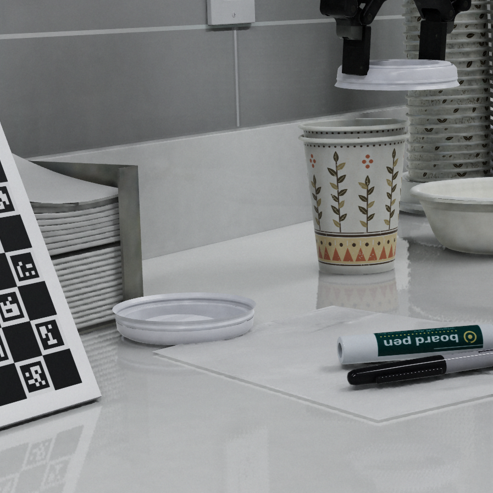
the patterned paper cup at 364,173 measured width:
7.3 cm
